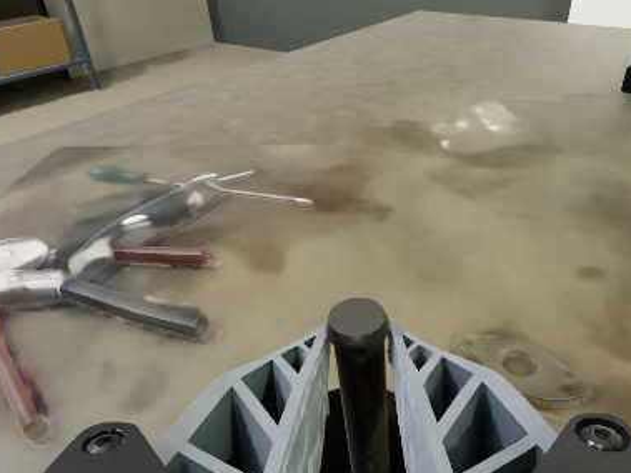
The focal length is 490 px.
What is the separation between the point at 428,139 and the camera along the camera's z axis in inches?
24.39

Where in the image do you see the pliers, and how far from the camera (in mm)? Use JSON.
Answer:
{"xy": [37, 285], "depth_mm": 387}

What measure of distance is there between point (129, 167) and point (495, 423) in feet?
1.958

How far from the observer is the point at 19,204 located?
54.5 cm

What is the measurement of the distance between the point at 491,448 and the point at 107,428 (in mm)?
57

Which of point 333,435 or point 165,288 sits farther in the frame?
point 165,288

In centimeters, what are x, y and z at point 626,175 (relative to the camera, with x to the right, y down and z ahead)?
(33.6, -6.6, 50.3)

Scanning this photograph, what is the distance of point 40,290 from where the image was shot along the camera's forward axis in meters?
0.388

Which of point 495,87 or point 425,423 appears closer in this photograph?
point 425,423

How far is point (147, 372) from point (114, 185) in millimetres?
299

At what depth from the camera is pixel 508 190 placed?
49.5 cm

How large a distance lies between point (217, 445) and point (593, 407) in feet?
0.901

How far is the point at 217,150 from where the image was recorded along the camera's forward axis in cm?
63.1

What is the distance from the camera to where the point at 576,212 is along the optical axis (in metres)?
0.451

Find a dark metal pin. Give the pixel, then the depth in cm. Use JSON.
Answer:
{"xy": [363, 338], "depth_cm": 10.4}

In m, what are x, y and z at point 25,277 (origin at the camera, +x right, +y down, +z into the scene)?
(-0.217, 0.031, 0.389)

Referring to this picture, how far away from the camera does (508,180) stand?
0.513m

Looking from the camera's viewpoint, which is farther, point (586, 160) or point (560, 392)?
point (586, 160)

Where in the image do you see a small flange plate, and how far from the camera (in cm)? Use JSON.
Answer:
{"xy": [556, 390], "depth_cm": 28.2}

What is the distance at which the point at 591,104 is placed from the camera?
0.689 metres
